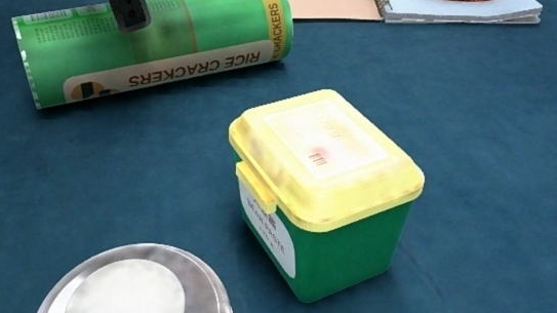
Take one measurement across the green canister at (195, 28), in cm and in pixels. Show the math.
Actual span ≈ 19.7 cm
Endpoints: (23, 63), (290, 10)
Apparent span = √((290 - 23)² + (63 - 10)²) = 272 px
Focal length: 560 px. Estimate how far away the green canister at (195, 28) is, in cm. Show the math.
Depth = focal length × actual span / apparent span = 560 × 19.7 / 272 = 40.6 cm
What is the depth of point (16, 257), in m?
0.30
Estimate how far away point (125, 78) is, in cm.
40.5
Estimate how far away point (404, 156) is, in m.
0.26
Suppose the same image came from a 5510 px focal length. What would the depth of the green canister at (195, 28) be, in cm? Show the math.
Depth = focal length × actual span / apparent span = 5510 × 19.7 / 272 = 399.1 cm
